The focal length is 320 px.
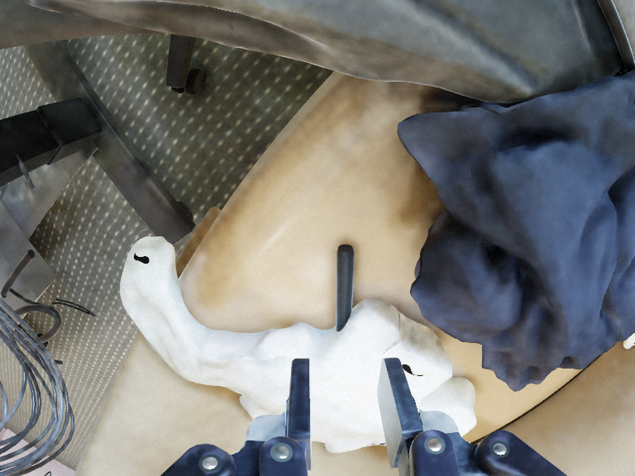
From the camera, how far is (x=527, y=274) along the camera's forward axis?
0.150 metres

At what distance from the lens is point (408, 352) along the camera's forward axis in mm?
197

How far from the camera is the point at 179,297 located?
0.779 ft

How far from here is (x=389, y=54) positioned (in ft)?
0.302

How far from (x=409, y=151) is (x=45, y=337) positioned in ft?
2.464

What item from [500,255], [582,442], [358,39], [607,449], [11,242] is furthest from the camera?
[11,242]

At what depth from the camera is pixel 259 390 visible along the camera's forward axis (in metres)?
0.214

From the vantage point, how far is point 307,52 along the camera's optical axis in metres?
0.118

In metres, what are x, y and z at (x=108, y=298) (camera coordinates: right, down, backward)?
(-0.553, 0.161, -0.720)

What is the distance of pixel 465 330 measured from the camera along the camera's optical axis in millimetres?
163

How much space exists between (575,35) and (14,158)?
20.09 inches

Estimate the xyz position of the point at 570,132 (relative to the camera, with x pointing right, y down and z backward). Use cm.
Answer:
(10.6, -4.4, -10.1)

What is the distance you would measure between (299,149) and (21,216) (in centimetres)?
72.5

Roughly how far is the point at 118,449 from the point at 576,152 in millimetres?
324

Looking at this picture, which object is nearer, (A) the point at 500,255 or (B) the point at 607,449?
(A) the point at 500,255

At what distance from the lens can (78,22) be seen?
0.118 metres

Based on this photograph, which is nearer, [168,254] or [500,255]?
[500,255]
